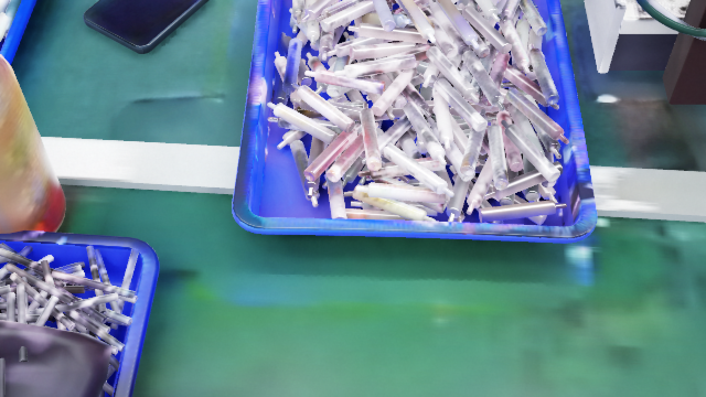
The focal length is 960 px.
1. From this vantage point, how far off is point 377,240?
Approx. 72.8 cm.
2. Does point 699,223 fall at a range of less than 200 cm from the camera? (Y/N)
Y.
3. What depth would a depth sensor at the camera report for the cylinder near 545,167?
Approx. 70.0 cm.
4. Find the real distance, not the image one, between point 348,164 and the cylinder near 545,167.
Approx. 14.5 cm.
